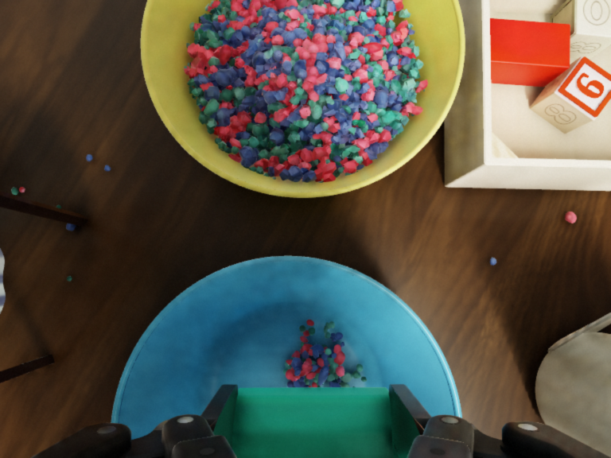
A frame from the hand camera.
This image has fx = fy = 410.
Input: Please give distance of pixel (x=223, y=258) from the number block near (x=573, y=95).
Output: 0.246 m.
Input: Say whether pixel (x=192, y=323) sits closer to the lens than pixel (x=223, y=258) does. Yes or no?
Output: Yes.
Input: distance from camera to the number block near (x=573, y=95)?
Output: 0.252 m.
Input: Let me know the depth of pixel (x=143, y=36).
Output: 0.220 m.
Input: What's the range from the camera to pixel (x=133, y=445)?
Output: 0.107 m.
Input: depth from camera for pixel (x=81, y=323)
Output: 0.273 m.
